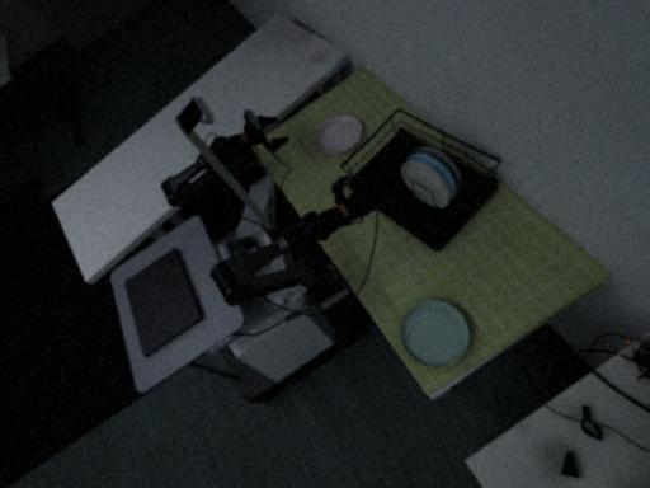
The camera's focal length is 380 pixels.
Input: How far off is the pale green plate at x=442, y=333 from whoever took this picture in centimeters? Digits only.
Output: 105.0
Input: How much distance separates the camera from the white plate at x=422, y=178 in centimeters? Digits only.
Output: 117.9
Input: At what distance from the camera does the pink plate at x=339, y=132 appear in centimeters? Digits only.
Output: 149.7
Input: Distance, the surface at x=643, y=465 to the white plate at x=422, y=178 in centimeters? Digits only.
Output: 86.6
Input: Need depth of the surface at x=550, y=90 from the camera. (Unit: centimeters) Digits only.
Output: 79.9
